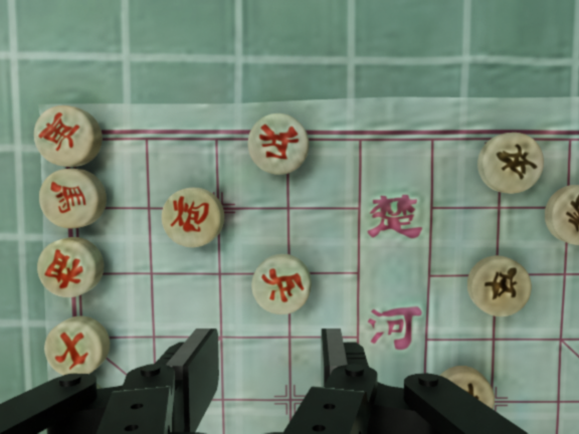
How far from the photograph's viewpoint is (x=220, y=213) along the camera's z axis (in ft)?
0.707

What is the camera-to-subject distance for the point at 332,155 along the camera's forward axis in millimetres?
220

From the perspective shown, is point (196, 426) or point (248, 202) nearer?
point (196, 426)

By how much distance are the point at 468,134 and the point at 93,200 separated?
16.0cm

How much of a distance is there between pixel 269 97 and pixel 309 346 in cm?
11.1

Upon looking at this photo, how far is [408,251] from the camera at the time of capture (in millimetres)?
222

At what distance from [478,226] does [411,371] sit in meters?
0.071

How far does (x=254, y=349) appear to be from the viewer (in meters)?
0.231

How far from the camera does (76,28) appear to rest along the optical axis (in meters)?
0.224

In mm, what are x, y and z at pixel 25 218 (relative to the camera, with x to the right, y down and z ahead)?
(-116, 1, 233)

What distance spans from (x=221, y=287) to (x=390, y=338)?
0.078 m

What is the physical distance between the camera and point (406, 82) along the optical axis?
0.216 metres

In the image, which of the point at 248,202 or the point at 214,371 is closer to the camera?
the point at 214,371

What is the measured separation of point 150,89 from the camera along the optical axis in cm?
22.4

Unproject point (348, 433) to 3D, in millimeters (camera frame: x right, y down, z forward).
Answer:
(11, 40, 93)

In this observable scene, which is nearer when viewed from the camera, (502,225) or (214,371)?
(214,371)

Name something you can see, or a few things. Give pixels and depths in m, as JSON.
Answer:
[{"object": "xiangqi cannon", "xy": [192, 226], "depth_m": 0.215}, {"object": "xiangqi disc", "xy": [272, 143], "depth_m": 0.210}, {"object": "xiangqi advisor", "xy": [86, 354], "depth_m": 0.224}, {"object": "xiangqi elephant", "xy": [66, 258], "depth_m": 0.221}, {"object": "xiangqi soldier", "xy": [280, 274], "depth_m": 0.215}, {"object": "xiangqi horse", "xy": [79, 195], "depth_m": 0.218}]

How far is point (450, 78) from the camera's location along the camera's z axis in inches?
8.44
